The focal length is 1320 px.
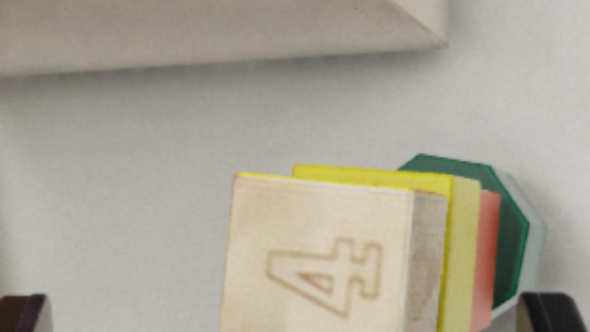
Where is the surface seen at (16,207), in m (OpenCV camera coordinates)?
(-0.076, 0.011, 0.357)

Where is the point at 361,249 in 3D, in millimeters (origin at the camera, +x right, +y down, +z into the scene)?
(10, 13, 200)

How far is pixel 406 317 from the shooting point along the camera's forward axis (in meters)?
0.20

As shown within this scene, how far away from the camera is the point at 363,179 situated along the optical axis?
230mm

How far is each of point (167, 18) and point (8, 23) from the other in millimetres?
34

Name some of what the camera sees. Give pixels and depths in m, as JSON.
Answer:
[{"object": "wooden block", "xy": [378, 291], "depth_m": 0.199}]

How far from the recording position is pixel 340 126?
333 millimetres

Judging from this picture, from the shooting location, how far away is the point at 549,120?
1.042ft

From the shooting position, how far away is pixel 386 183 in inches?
9.02

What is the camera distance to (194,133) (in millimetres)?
344

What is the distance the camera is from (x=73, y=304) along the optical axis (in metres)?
0.35

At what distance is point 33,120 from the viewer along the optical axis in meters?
0.36
